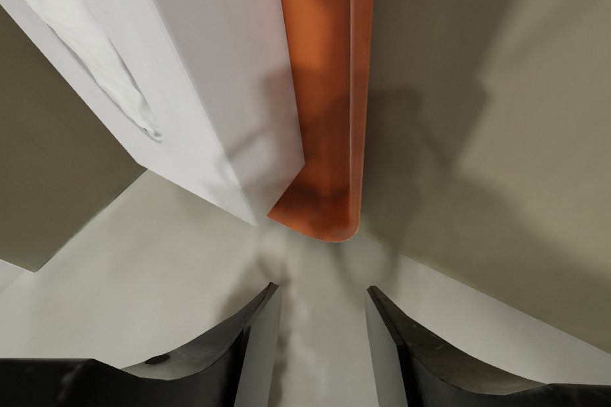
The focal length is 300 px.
Input: What left-right shift would put the TCP in line with the surface at (87, 252)? In mm, please. Leave out the unit. Use signs: + is left.
Output: +222
Input: Is the surface at (28, 298) to the gripper's left or to its right?
Output: left
Input: Need the left-right offset of the surface at (466, 25) wrt the fingertips. In mm, please. Leave out the unit. Use signs: + is left.
Output: -47
